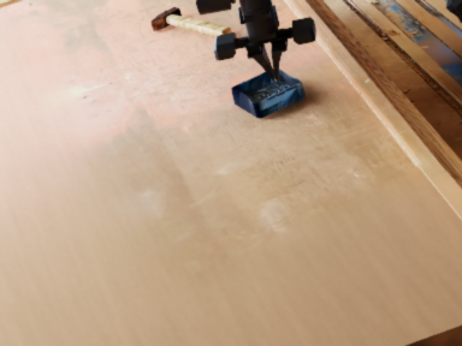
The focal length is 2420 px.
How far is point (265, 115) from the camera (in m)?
4.46
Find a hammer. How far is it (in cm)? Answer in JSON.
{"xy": [183, 23], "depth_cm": 489.1}
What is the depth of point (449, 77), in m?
5.10
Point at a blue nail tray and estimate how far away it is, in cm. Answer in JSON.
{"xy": [273, 101], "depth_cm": 445.8}
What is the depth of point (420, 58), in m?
5.21
